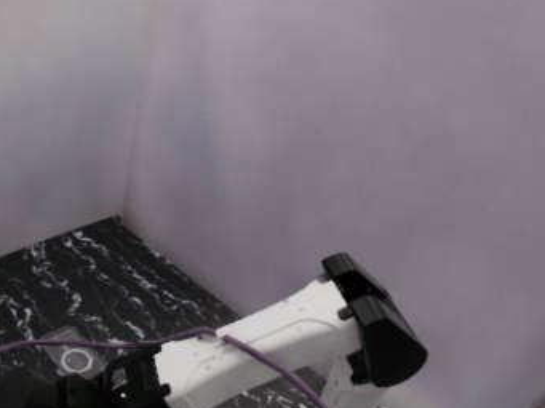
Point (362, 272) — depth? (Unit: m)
0.458
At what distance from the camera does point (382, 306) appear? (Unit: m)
0.415
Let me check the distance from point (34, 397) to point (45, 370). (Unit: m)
0.450
